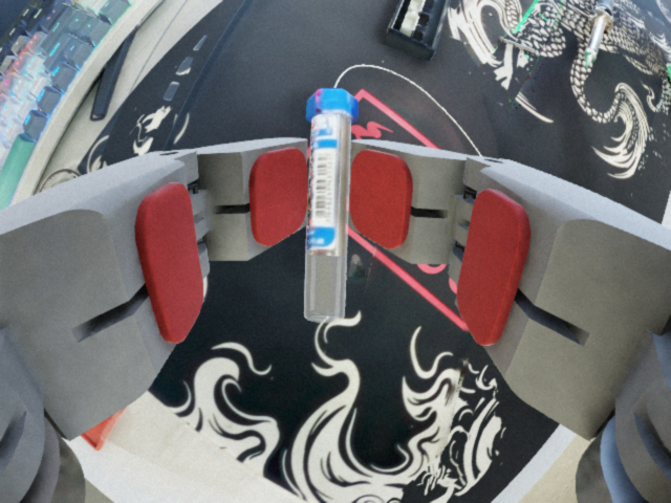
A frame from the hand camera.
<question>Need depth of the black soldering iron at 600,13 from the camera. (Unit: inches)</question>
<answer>The distance between the lens and the black soldering iron at 600,13 is 6.7 inches.</answer>
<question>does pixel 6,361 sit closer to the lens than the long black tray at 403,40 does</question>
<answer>yes</answer>
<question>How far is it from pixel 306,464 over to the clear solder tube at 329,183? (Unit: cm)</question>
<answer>The segment joining pixel 306,464 and the clear solder tube at 329,183 has a length of 17.2 centimeters.</answer>
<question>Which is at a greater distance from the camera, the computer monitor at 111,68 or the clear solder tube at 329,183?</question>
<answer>Between the computer monitor at 111,68 and the clear solder tube at 329,183, the more distant from the lens is the computer monitor.</answer>
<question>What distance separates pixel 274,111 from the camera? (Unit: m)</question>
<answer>The range from the camera to pixel 274,111 is 0.175 meters.</answer>
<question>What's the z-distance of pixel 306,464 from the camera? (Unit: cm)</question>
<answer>Seen from the camera, pixel 306,464 lies at a depth of 17.8 centimeters.</answer>
